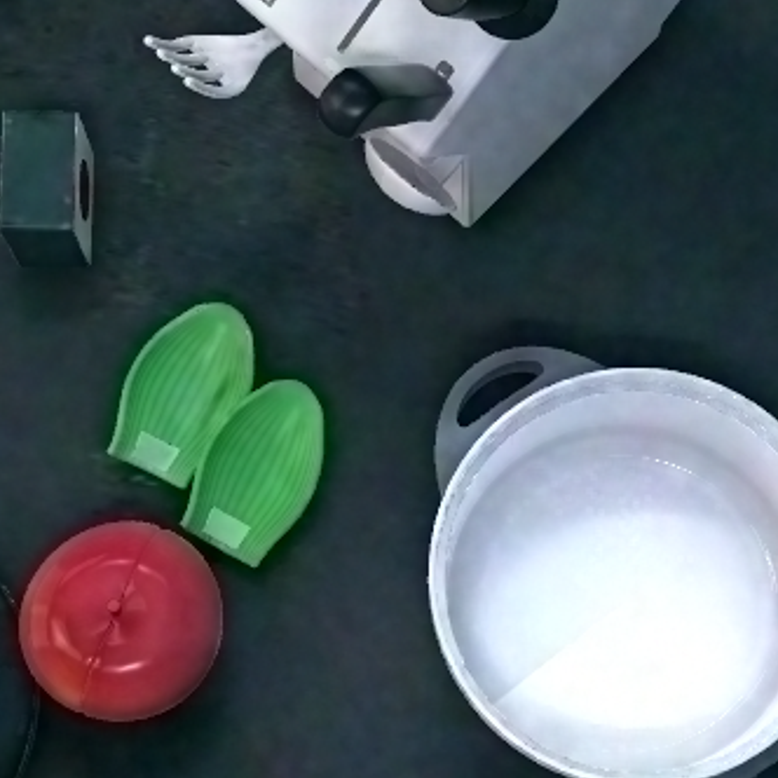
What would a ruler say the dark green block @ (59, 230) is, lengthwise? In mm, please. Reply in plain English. It's 48 millimeters long.
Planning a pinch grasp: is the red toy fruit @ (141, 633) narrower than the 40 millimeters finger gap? no
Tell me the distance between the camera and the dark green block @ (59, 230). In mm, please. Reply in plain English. Somewhere near 620 millimeters.
